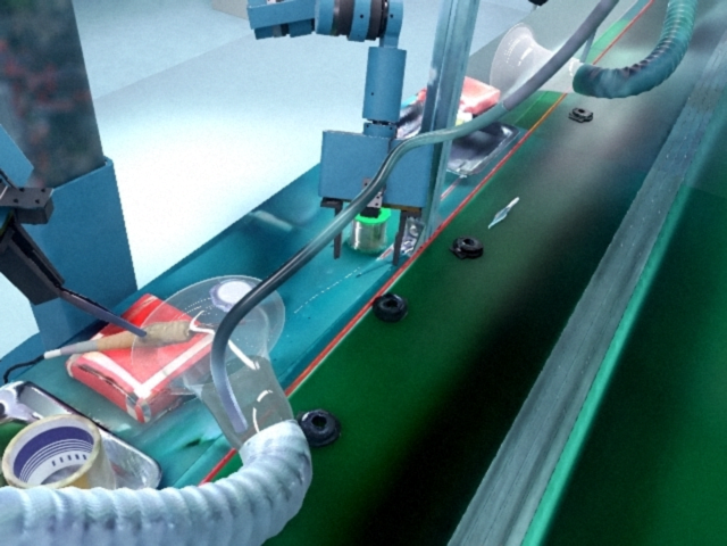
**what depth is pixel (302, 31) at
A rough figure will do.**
105cm

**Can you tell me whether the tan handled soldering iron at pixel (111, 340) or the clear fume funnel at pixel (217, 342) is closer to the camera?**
The clear fume funnel

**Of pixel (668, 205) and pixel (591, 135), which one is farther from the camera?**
Pixel (591, 135)

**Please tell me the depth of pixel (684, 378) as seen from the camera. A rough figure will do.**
88cm

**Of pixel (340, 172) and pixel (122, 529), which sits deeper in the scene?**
Pixel (340, 172)

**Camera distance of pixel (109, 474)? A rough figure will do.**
66cm

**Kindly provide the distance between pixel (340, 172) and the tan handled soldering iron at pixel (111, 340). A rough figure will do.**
35cm

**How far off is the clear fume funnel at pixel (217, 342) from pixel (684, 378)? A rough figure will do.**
66cm

